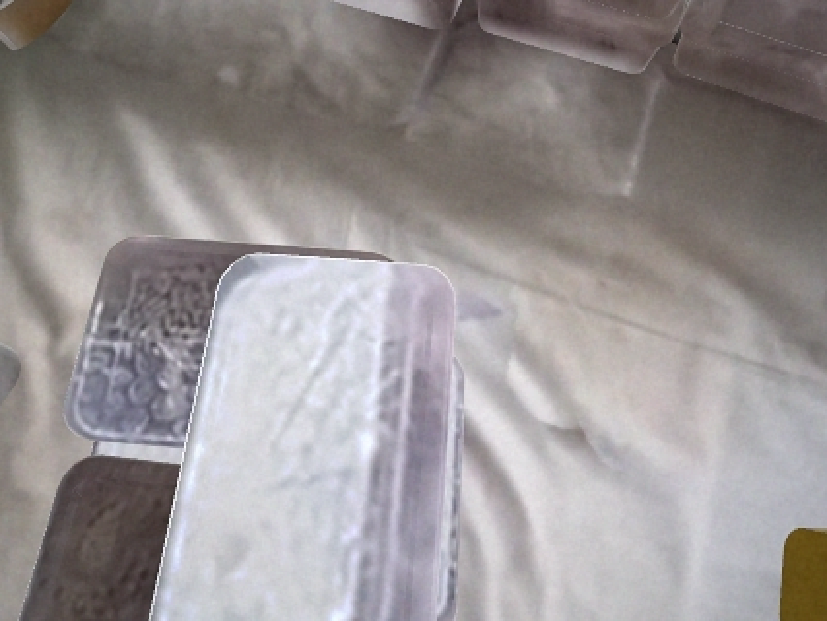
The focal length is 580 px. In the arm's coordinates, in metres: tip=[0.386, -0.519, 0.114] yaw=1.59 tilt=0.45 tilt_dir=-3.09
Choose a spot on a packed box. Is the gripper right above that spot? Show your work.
Packed box: at (297, 526)
Where the gripper would land: (413, 523)
Error right in the picture: about -0.035 m
Error up in the picture: about 0.000 m
Picture right, in the arm's axes = (cos(yaw), sin(yaw)) = (cos(1.59), sin(1.59)) = (-0.019, 1.000)
Picture up, in the arm's axes = (-sin(yaw), cos(yaw)) = (-1.000, -0.019)
Move = error right * picture right + error up * picture up = -0.035 * (-0.019, 1.000) + 0.000 * (-1.000, -0.019) = (0.001, -0.035) m
New position = tip + move = (0.386, -0.519) + (0.001, -0.035) = (0.387, -0.554) m
Length of the move = sqrt(0.001^2 + (-0.035)^2) = 0.035 m
Lined up (within 0.02 m)? 0.035 >= 0.02, so no
